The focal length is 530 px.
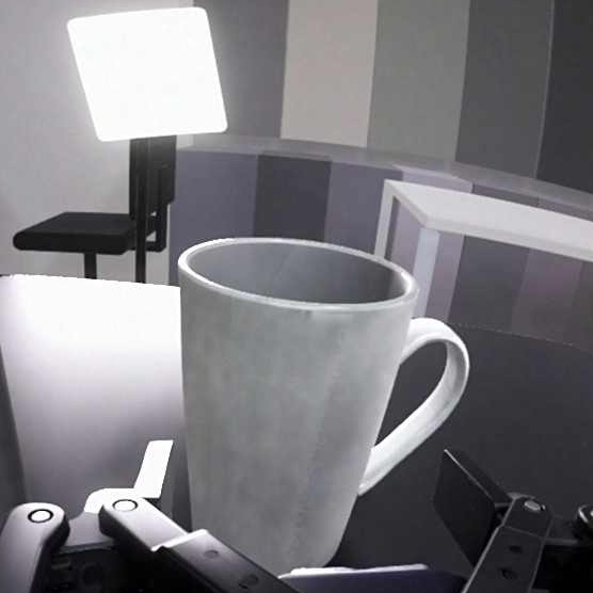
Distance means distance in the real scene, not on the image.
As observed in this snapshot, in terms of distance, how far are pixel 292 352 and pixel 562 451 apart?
264 mm

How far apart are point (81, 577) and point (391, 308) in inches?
4.46

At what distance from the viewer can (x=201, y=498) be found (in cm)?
19.2

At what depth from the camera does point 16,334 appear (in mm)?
395

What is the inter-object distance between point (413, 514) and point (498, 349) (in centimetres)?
27.4

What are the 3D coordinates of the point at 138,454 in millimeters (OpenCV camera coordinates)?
(-86, 85, 268)

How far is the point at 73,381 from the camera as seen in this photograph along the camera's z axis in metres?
0.334

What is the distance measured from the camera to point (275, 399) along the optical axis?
15.9cm

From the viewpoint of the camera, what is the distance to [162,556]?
3.28 inches

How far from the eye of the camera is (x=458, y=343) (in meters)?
0.207

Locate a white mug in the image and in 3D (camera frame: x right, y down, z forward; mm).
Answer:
[314,396], at (6, 30, 159)

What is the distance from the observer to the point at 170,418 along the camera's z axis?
0.306 metres

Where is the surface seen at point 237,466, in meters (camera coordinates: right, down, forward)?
(-0.020, 0.058, 0.173)

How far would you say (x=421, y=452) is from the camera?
30.3 cm
